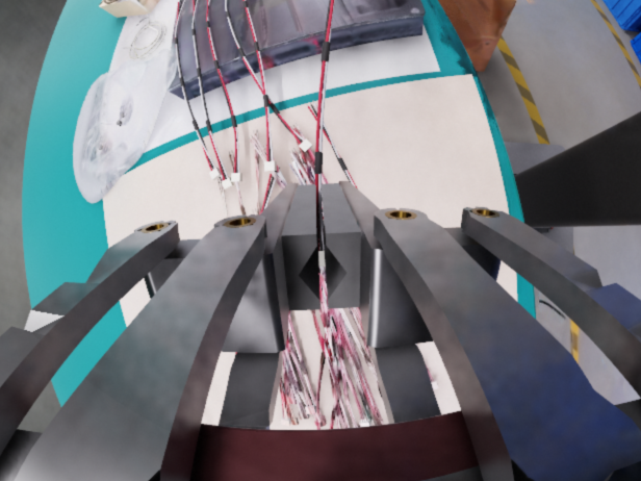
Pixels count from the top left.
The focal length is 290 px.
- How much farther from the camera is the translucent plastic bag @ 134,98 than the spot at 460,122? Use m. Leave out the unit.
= 0.05
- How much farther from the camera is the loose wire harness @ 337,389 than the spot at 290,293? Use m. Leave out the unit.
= 0.11
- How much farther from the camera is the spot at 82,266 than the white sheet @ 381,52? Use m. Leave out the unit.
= 0.10
